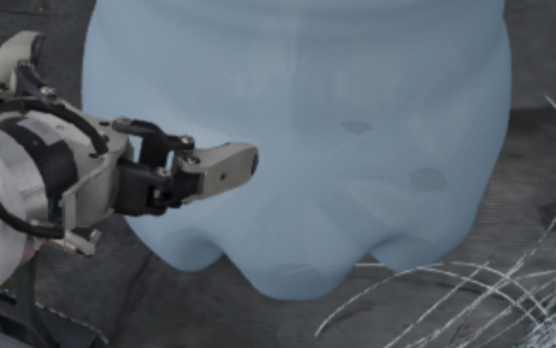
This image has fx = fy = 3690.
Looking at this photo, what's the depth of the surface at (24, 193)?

1.73 meters.

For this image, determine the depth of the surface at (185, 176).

1.81 meters.

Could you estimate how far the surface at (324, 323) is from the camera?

2.04 meters.

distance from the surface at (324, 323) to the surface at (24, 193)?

0.35 meters.

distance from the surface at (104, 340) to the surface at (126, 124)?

0.11 meters.

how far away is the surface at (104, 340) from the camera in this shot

1.82 meters.

